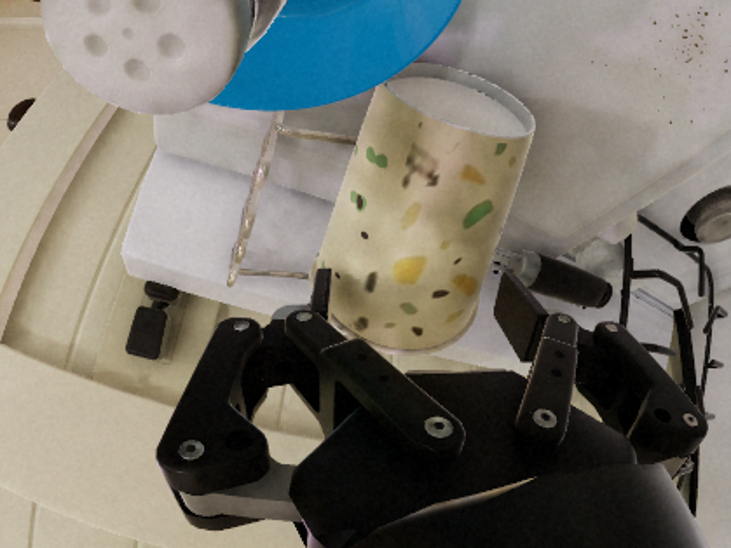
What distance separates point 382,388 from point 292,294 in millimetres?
163

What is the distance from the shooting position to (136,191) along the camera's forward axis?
291 mm

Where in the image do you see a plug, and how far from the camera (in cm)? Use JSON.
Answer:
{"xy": [154, 346], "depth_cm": 21.9}

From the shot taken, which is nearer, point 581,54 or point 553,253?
point 581,54

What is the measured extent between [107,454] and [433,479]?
22.8 centimetres

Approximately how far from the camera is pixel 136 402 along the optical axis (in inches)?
8.30

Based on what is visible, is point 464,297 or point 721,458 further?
point 721,458

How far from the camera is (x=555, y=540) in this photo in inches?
1.29

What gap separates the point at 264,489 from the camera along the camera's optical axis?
0.069m

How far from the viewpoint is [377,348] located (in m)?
0.171

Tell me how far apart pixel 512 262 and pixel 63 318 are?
0.328 meters

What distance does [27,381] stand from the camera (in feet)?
0.597

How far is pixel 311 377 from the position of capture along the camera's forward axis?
121 mm

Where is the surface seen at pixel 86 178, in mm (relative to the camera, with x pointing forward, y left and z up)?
(273, 246, 86)

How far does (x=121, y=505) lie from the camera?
17.9 centimetres

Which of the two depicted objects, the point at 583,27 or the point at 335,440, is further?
the point at 583,27

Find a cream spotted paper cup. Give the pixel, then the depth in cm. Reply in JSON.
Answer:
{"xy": [410, 152], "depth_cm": 11.7}

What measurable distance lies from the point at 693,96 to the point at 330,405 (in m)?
0.203

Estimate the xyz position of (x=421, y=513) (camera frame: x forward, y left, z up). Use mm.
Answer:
(45, -8, -32)
